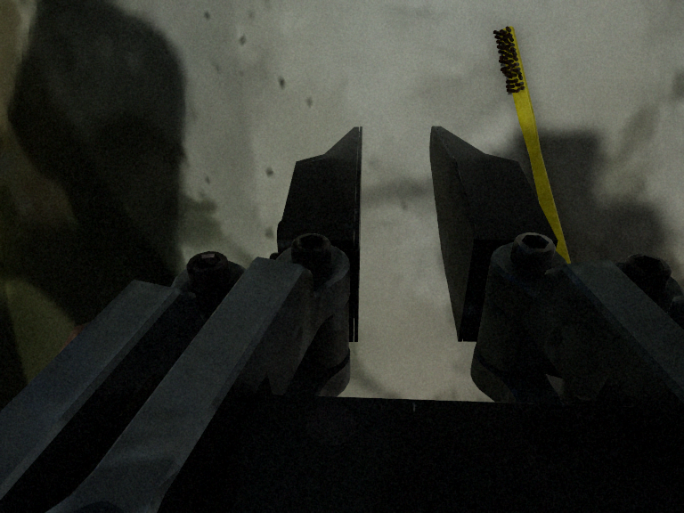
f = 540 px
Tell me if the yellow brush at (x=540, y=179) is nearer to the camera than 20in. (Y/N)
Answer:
Y
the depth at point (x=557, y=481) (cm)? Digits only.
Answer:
5
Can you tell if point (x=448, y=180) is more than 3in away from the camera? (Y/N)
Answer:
Y
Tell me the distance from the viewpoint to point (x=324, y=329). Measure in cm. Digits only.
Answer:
7
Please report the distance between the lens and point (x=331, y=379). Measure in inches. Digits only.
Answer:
3
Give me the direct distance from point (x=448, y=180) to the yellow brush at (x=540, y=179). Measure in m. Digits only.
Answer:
0.29
